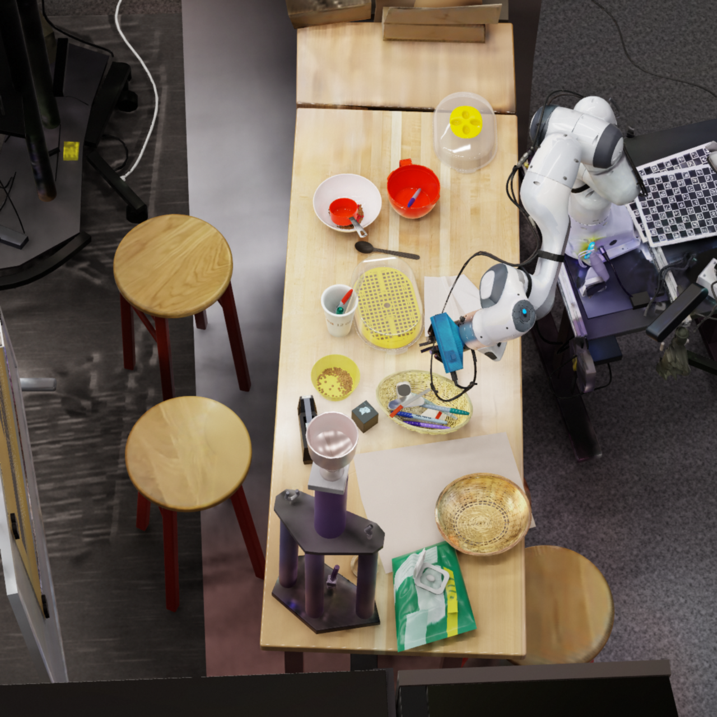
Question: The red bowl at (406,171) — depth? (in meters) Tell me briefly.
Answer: Roughly 4.64 m.

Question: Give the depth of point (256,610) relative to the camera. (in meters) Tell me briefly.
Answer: 5.13 m.

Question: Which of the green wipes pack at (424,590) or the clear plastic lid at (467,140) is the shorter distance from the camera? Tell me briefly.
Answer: It's the green wipes pack.

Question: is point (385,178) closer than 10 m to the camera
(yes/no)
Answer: yes

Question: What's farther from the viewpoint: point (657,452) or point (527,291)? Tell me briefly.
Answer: It would be point (657,452).

